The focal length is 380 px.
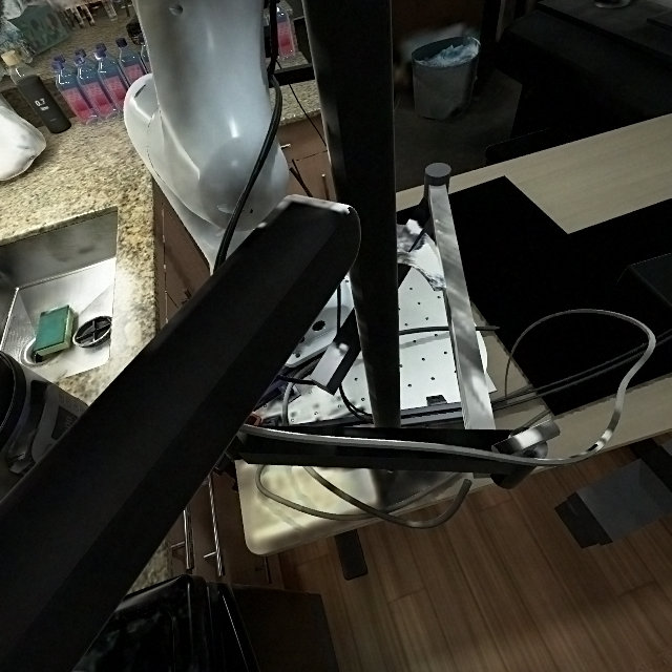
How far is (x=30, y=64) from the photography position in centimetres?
136.3

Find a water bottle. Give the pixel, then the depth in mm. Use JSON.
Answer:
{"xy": [66, 89], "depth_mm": 1210}

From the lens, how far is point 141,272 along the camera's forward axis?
831 millimetres

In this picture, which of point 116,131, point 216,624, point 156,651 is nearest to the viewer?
point 156,651

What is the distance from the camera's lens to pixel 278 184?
1.186ft

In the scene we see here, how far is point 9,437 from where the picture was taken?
16.80 inches

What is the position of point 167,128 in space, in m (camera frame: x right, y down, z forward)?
(-0.148, -0.182, 0.337)

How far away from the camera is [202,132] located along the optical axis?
1.066 ft

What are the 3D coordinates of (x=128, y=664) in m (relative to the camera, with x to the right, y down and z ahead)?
(-0.214, 0.338, 0.396)

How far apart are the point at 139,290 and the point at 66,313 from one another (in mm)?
326

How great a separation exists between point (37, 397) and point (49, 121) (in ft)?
4.12

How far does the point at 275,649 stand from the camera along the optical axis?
0.60 metres

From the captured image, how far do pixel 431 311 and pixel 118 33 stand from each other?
1.64 meters

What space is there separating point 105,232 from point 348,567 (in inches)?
46.13

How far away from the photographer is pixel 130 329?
0.74 metres

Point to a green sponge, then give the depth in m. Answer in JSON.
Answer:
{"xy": [57, 328], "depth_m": 0.947}

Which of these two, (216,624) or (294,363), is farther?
(294,363)

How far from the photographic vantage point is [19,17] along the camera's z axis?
134.9cm

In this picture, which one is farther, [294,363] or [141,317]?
[141,317]

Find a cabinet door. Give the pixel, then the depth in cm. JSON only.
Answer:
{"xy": [179, 268], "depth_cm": 112.4}
